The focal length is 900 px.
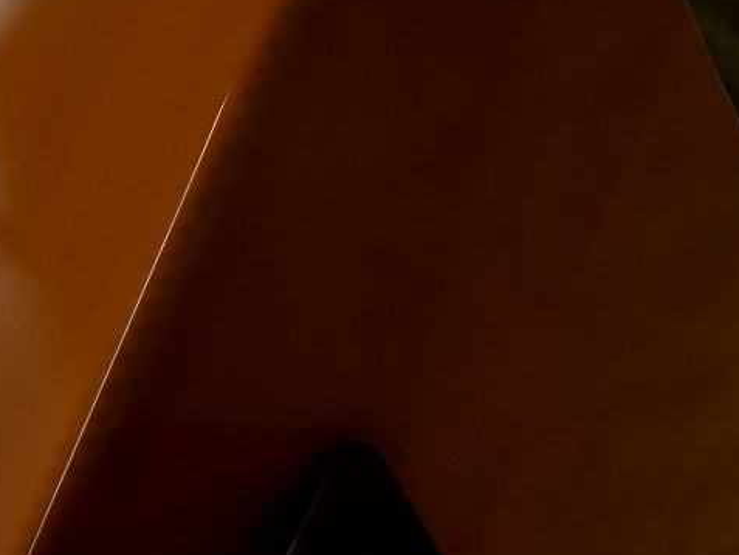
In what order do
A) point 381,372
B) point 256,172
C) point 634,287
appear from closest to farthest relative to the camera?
point 256,172 < point 381,372 < point 634,287

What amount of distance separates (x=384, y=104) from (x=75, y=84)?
0.040m

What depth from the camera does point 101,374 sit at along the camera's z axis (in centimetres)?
8.5

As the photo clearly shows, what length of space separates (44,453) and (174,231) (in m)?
0.025

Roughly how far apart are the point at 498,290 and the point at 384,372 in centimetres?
2.8

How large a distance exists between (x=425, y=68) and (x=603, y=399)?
80 mm

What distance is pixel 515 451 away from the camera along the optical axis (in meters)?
0.146

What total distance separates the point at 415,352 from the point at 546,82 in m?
0.048

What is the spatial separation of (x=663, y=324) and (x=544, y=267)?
2.08 inches

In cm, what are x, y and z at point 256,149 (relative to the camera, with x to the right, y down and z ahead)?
(-1.2, -1.4, 9.5)

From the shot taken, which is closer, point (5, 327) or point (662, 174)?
point (5, 327)

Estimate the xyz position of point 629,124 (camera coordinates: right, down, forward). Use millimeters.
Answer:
(46, -27, 165)

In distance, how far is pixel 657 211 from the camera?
17.9cm

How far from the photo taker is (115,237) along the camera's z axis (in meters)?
0.094

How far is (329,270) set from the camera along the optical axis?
4.18 inches

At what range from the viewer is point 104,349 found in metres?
0.087

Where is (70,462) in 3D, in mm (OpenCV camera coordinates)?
(-28, 17, 83)

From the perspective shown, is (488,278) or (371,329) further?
(488,278)

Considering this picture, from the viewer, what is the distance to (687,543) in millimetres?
214

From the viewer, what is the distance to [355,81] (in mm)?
106

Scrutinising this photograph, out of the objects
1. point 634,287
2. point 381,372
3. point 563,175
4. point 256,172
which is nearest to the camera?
point 256,172

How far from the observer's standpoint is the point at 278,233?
99mm
